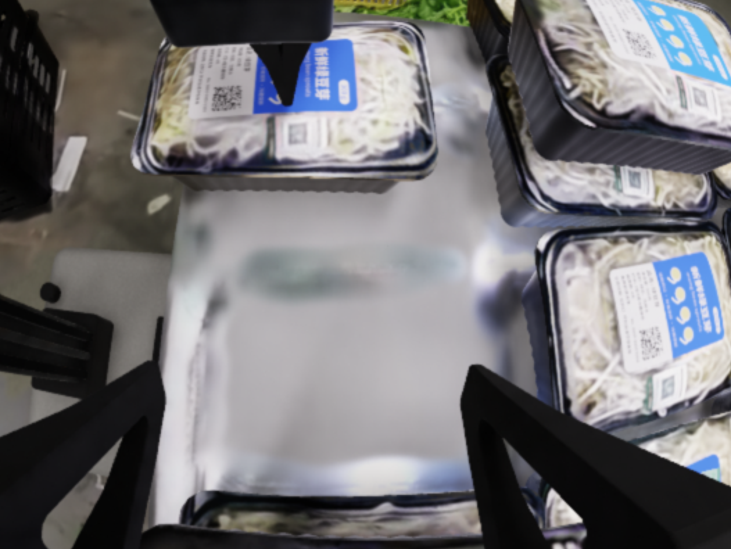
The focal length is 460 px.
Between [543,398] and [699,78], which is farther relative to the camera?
[543,398]

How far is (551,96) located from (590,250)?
0.09 m

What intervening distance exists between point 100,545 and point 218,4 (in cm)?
12.2

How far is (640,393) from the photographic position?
9.11 inches

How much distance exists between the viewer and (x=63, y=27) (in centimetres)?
122.2

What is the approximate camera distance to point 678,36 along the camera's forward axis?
199mm

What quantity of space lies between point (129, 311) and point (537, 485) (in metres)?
0.80

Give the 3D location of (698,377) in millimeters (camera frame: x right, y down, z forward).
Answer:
(216, 67, 237)

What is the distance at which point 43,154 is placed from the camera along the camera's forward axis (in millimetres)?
1018

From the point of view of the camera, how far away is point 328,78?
256mm

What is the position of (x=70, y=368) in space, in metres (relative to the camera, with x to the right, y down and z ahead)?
(-0.473, 0.158, 0.622)

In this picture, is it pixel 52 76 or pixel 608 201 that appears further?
pixel 52 76

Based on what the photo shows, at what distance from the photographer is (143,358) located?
2.578ft

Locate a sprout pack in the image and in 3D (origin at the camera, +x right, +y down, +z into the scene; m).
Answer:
(612, 356), at (0.140, 0.047, 0.231)

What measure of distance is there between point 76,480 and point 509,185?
28.7cm

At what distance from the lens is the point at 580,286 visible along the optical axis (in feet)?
0.78

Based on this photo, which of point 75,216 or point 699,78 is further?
point 75,216

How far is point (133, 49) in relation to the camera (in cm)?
121.0
